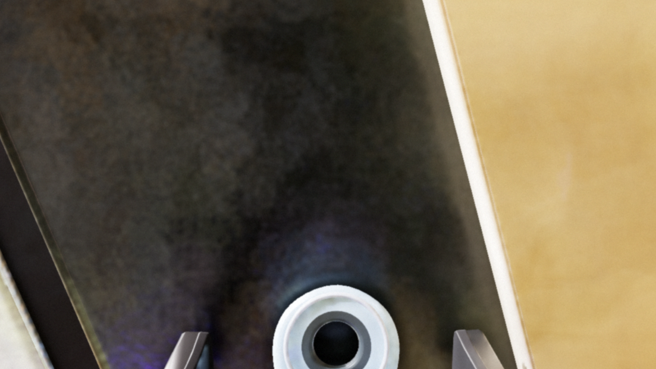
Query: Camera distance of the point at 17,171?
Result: 165 mm
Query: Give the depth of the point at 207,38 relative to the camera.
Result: 157 mm
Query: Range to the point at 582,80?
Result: 143 mm
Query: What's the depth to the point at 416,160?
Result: 165 mm
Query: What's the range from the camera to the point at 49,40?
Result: 157 mm
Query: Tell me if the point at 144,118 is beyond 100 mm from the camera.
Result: yes
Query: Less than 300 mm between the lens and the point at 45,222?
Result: yes
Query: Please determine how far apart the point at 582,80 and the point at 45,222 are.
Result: 137 mm
